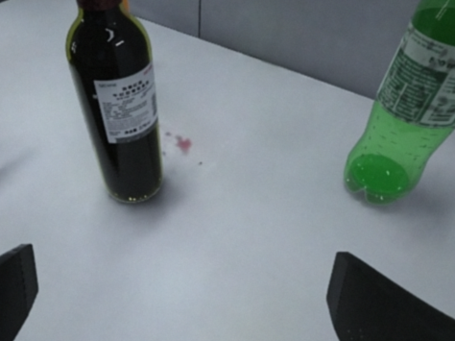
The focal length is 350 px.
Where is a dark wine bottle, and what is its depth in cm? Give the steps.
Position in the image: (100, 78)
Edges: (71, 74), (153, 66)
Size in the image = sqrt((153 - 71)^2 + (74 - 66)^2) = 82 px
Actual size ≈ 5.8 cm
Distance = focal length * actual size / size in the image = 350 * 5.8 / 82 = 24.8 cm
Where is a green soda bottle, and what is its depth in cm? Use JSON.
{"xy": [452, 26], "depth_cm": 21.0}
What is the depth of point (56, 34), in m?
0.589
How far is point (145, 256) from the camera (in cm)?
30.3
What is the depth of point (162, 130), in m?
0.415
